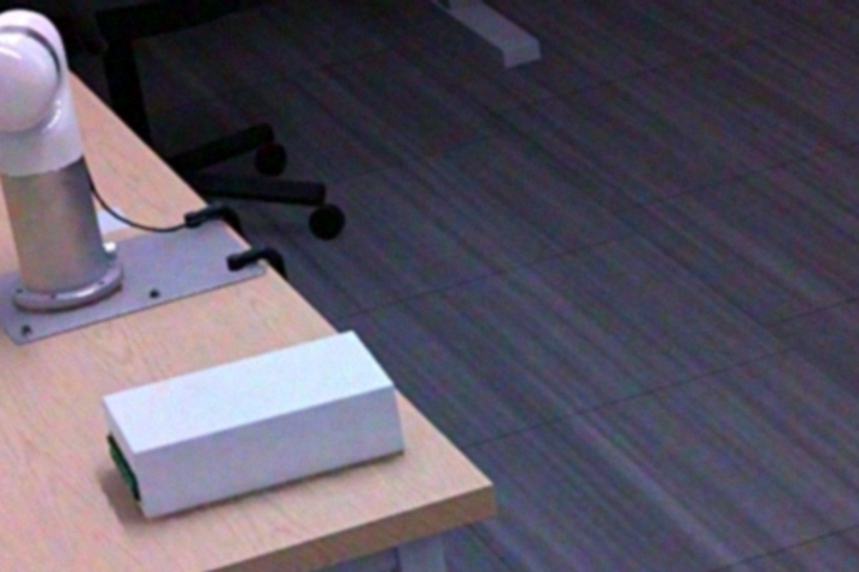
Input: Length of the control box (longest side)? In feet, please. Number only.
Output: 1
